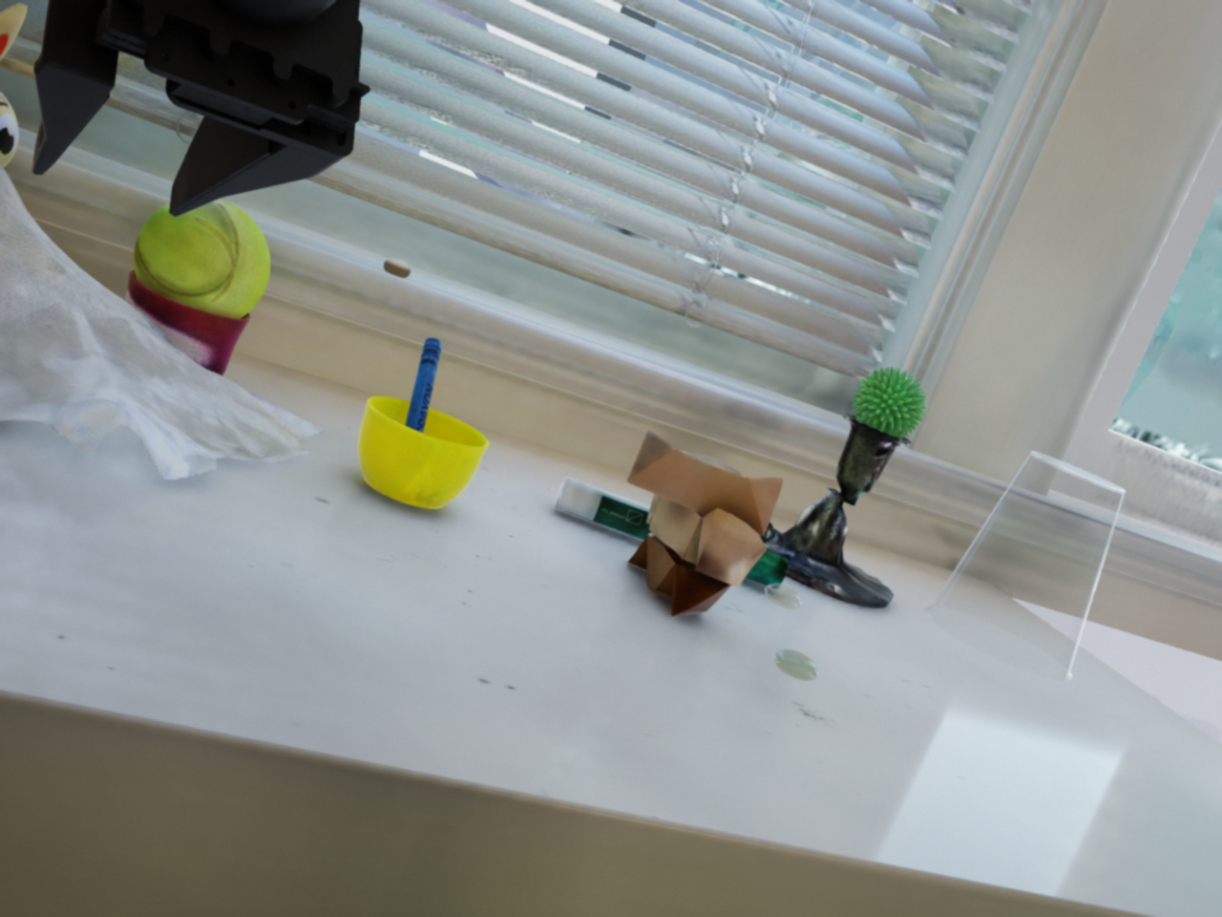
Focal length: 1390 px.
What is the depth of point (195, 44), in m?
0.40
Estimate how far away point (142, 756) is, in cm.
33.8
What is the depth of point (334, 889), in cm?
36.7
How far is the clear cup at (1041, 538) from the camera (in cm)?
74.8
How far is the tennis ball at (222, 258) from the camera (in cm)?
61.3
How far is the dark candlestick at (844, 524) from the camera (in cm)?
75.5
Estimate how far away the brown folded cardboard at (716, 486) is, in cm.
59.6
